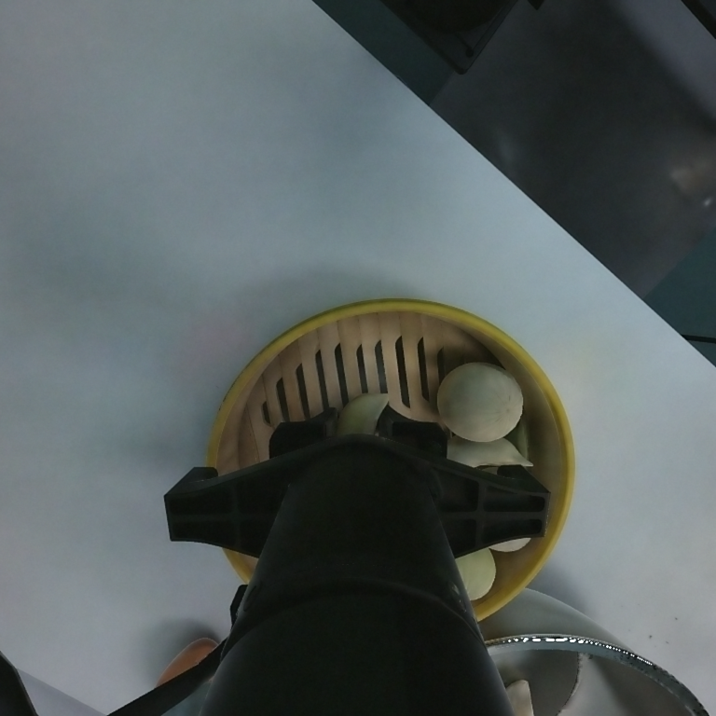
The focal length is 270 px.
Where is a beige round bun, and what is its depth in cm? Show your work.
Location: (472, 388)
Opposite edges: (480, 362), (480, 441)
Size in pixels = 441 - 362 = 79 px
Actual size ≈ 4.7 cm
Depth = focal length · actual size / size in pixels = 270 · 4.7 / 79 = 16.1 cm
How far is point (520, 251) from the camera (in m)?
0.201
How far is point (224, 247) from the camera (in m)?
0.199
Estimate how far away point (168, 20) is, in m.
0.177
